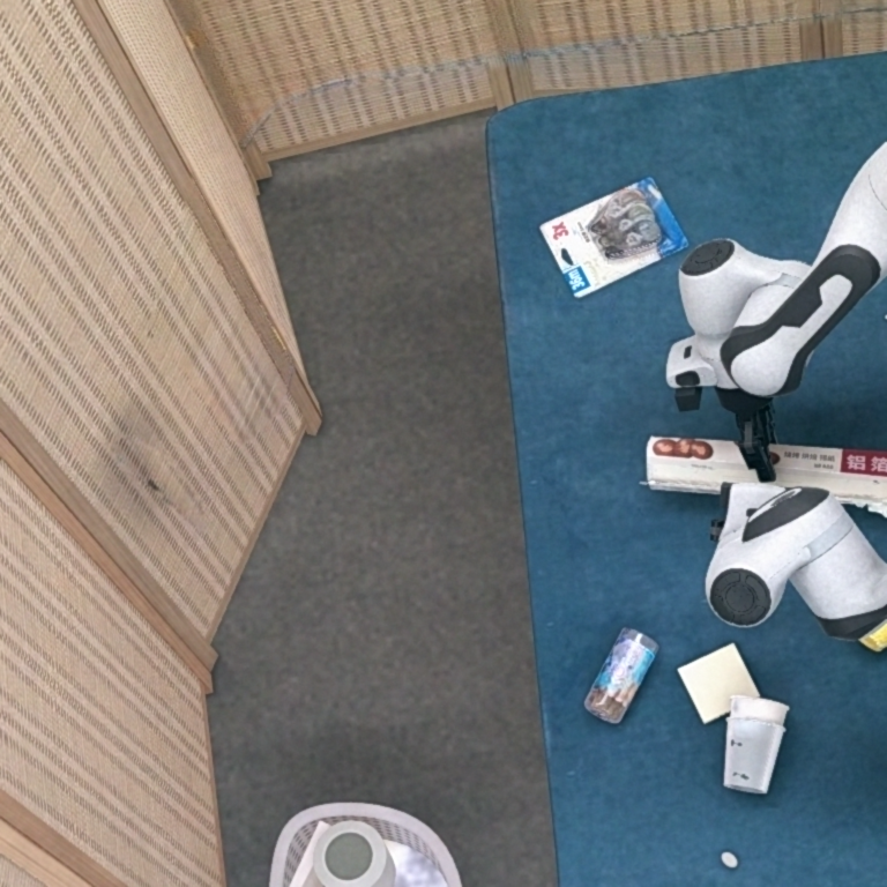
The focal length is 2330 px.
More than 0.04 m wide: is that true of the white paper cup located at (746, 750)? yep
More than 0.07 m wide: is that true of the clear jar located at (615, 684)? nope
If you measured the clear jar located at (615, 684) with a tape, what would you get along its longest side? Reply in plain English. It's 0.11 m long.
